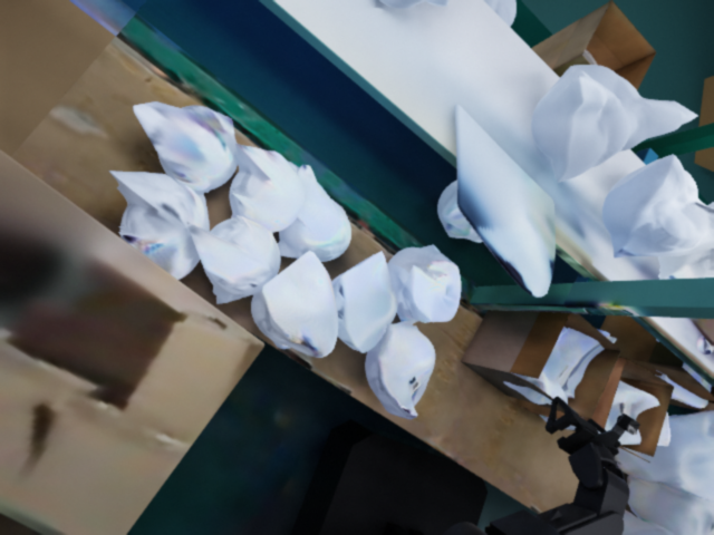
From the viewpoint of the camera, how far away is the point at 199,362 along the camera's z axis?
0.775 meters

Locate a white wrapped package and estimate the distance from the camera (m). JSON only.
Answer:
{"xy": [293, 294], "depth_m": 0.972}

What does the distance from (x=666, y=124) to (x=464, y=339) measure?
27.29 inches

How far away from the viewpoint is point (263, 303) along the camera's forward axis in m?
1.013

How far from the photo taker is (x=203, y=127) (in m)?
0.937

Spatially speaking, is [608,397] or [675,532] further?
[675,532]

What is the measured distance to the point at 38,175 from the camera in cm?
97.8

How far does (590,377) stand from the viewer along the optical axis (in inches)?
47.23

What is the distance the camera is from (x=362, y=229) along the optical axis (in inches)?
48.76

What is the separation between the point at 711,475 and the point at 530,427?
48.8 cm

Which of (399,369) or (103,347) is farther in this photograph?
(399,369)

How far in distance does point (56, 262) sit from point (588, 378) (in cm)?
110.2

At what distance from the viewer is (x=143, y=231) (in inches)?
35.16

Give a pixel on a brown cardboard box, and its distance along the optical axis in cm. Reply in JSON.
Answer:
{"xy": [497, 331], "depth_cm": 128.7}

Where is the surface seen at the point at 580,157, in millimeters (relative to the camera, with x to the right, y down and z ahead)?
(370, -182, 857)

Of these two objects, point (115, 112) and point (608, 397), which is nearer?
point (115, 112)

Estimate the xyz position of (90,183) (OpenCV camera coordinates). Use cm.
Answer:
(-52.0, -16.5, 101.3)

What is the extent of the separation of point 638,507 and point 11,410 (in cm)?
159.1

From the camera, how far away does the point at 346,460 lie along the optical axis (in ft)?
5.699

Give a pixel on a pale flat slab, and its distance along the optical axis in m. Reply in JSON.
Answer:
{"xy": [523, 212], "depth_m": 0.910}
